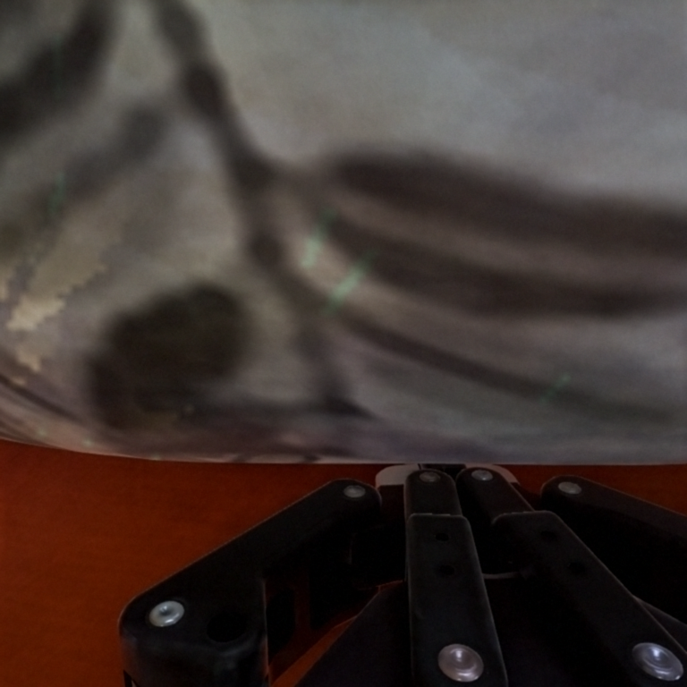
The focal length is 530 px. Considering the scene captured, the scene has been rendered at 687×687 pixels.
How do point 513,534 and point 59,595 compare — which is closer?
point 513,534

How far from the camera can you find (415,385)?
0.231 ft

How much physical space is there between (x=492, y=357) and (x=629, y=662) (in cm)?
4.3

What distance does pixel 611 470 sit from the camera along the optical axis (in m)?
0.161

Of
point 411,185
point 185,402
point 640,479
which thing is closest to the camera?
point 411,185

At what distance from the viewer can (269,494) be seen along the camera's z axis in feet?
0.555

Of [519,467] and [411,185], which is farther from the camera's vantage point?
[519,467]

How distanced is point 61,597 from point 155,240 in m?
0.147

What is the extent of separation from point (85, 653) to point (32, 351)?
0.116 meters

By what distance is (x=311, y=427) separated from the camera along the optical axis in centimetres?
8.2

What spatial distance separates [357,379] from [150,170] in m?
0.036

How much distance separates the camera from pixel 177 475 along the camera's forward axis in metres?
0.177

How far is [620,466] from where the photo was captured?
0.528ft

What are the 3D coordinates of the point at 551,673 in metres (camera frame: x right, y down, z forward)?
(0.029, 0.046, 0.073)

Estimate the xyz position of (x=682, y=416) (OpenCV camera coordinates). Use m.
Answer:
(0.045, 0.010, 0.069)

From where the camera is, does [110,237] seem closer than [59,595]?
Yes

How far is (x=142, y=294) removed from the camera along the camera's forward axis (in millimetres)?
66

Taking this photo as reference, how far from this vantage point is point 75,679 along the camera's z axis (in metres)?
0.146

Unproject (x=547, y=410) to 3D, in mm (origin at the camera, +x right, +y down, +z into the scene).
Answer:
(27, 9, 71)

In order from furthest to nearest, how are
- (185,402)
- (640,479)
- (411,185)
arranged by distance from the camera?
(640,479), (185,402), (411,185)

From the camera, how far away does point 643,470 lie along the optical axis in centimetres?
15.9

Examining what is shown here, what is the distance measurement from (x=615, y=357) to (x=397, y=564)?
0.077 meters

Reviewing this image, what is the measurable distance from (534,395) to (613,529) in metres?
0.059
